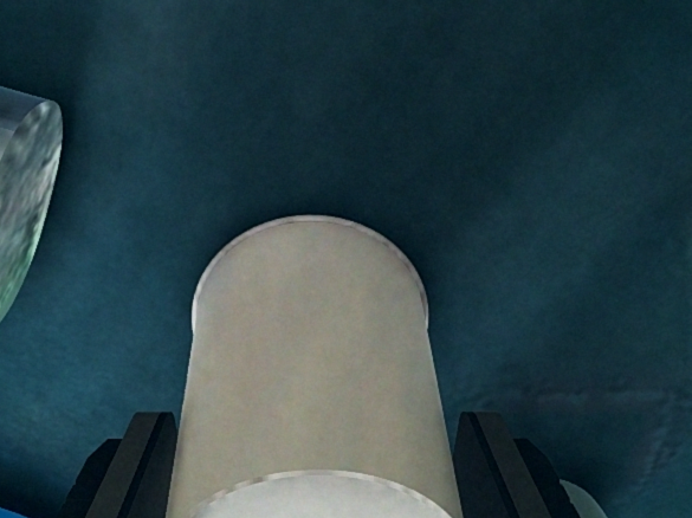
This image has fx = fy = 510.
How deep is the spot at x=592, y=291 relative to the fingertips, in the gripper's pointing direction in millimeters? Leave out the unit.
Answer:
56
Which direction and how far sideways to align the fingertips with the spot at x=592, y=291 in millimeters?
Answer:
right 84
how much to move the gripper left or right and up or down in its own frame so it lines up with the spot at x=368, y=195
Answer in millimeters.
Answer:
right 14, up 38
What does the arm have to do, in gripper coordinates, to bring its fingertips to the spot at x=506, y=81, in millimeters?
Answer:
right 47, up 67, forward 56
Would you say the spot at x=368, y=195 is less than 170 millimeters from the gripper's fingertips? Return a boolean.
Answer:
True
